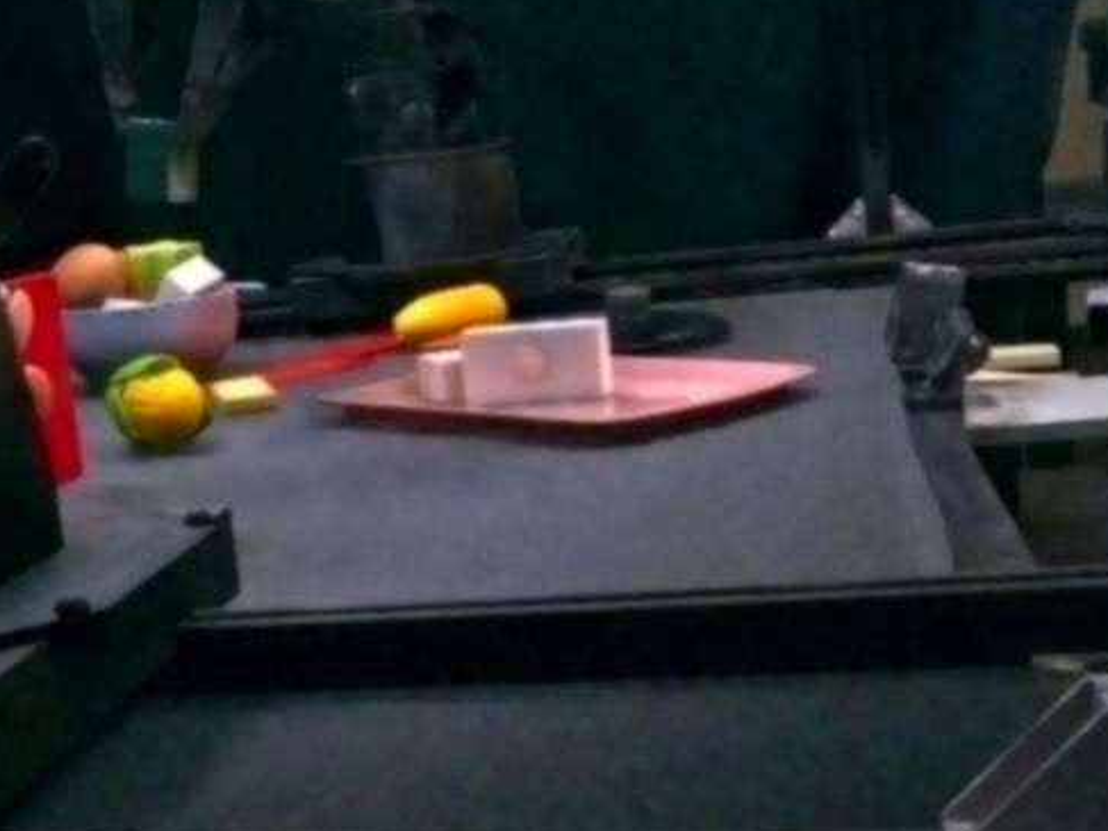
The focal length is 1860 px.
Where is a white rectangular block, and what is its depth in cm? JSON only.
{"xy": [569, 365], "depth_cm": 91.2}
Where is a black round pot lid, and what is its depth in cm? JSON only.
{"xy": [633, 326], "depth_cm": 107.1}
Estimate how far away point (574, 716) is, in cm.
46.0
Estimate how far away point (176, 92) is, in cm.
155.7
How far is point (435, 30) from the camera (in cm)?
132.2
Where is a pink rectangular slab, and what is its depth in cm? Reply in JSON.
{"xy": [640, 381], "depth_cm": 95.1}
